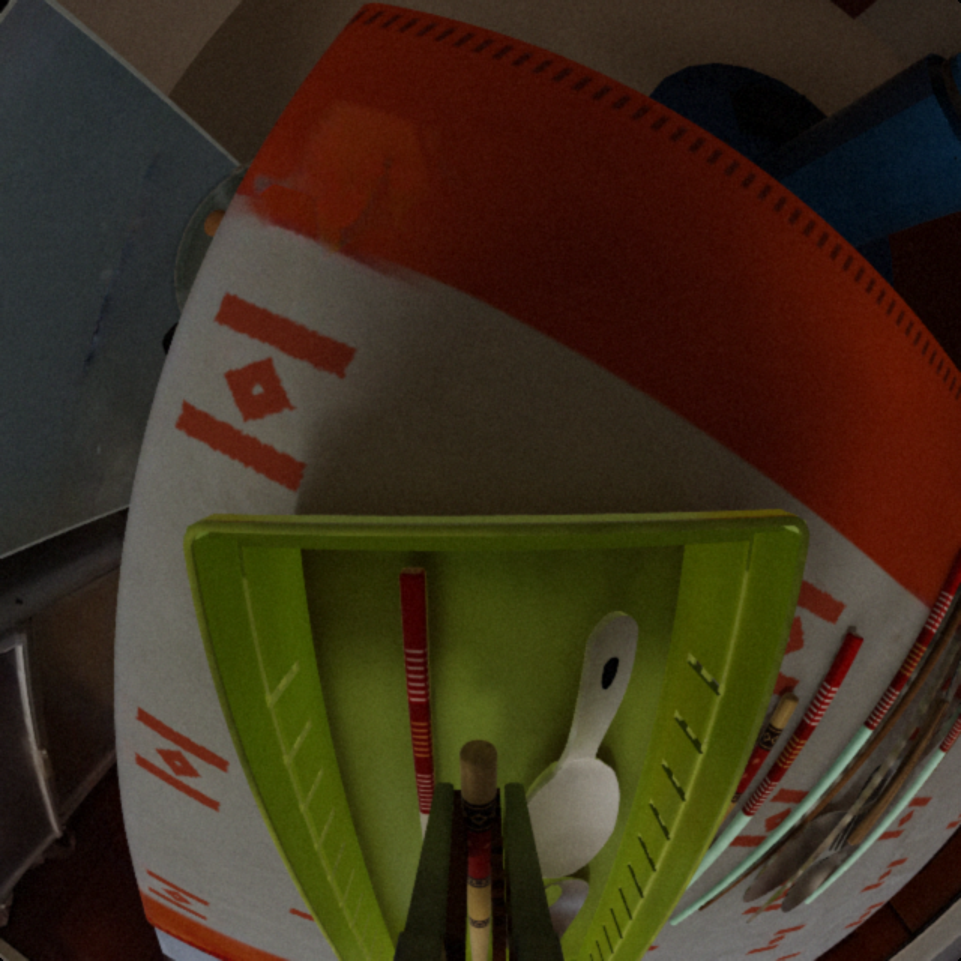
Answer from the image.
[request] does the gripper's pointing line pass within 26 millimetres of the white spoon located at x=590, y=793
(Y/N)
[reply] N
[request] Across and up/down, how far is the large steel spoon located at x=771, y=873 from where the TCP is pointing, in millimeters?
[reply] 150 to the right / 139 down
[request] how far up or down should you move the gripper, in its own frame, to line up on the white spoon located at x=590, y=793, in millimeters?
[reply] 42 down
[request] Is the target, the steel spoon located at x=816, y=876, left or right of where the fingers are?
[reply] right
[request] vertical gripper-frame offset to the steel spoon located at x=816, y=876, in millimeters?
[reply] 162 down
